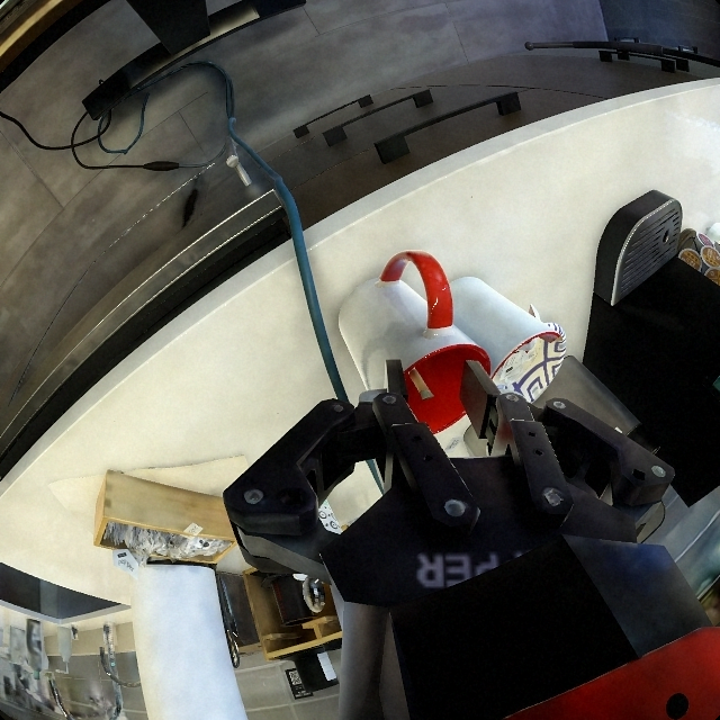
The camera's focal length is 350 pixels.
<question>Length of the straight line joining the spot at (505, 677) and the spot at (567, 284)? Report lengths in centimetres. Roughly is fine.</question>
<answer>about 46 cm</answer>
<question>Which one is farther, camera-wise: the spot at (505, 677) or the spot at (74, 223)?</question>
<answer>the spot at (74, 223)</answer>
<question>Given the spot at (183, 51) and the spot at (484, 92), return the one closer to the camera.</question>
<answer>the spot at (484, 92)</answer>
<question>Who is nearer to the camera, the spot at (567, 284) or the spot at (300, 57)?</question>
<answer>the spot at (567, 284)</answer>
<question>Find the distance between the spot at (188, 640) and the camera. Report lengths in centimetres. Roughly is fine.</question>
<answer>about 32 cm</answer>
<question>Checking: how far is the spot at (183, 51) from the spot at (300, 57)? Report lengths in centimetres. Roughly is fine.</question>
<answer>about 35 cm</answer>
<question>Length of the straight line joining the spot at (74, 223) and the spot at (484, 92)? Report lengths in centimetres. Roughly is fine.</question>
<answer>about 114 cm</answer>
